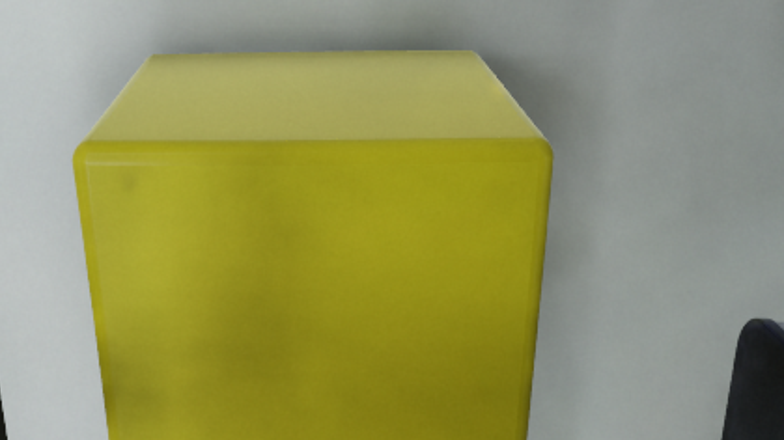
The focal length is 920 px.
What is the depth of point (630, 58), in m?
0.139
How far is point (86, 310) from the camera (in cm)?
15.4
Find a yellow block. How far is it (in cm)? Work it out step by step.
Pixel: (277, 327)
Edge pixels: (89, 295), (541, 283)
Span in the image = √((541 − 89)² + (295 − 283)²) = 452 px
Actual span ≈ 4.8 cm
Depth = focal length × actual span / span in the image = 920 × 4.8 / 452 = 9.8 cm
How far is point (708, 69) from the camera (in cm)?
14.0
